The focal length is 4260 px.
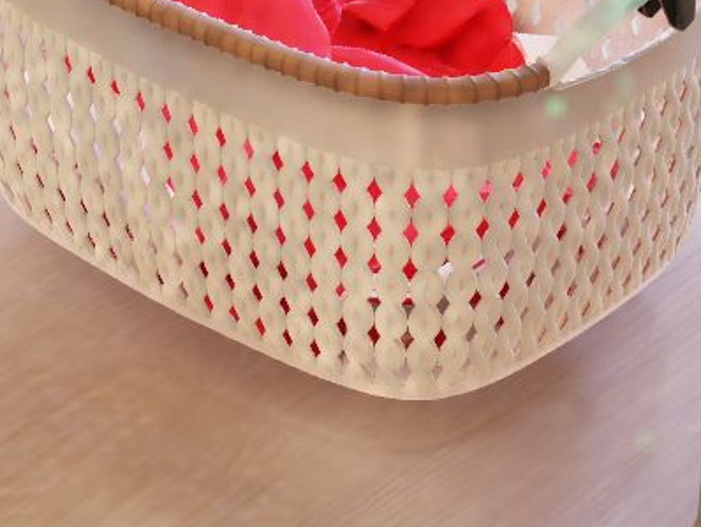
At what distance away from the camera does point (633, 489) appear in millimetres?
1539

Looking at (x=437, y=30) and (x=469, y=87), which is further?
(x=437, y=30)

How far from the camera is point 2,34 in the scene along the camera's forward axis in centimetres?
155.8

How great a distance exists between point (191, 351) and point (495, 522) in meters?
0.150

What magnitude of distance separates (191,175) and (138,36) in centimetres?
5.4

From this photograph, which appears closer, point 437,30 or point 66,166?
point 66,166

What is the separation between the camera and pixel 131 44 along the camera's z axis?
149.9 centimetres

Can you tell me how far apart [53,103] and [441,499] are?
20.2cm

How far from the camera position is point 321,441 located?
1.557m

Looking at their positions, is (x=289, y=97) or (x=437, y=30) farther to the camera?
(x=437, y=30)

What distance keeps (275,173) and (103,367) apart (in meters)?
0.145

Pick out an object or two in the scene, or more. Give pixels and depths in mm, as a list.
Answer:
- laundry basket (428, 140): 1448 mm

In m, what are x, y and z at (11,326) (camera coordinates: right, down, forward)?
(-0.128, 0.024, 1.610)

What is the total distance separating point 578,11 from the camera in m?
1.649

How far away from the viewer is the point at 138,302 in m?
1.627

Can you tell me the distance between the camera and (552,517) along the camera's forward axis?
59.98 inches

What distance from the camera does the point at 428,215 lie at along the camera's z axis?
1467mm

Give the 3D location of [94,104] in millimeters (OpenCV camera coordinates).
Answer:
(-92, -57, 1529)
